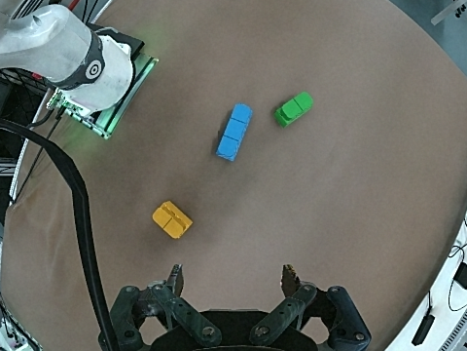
Before grasping the yellow block seen at x=169, y=214, does the gripper need to go left? Answer in JSON. -> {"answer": true}
Along the approach direction, how far is the yellow block seen at x=169, y=214 past the fingertips (cm)? Answer in JSON. -> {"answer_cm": 18.2}
What planar nudge makes the fingers point straight at the green block seen at x=289, y=115 (cm)? Answer in JSON. Use signs: + is right and down. -> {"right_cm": 10.0, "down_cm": -17.1}
Compute the lateral displacement of the blue block seen at x=229, y=144 from the center of the fingertips. Report lengths in cm. Answer in JSON. Positive means right. -> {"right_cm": -0.2}
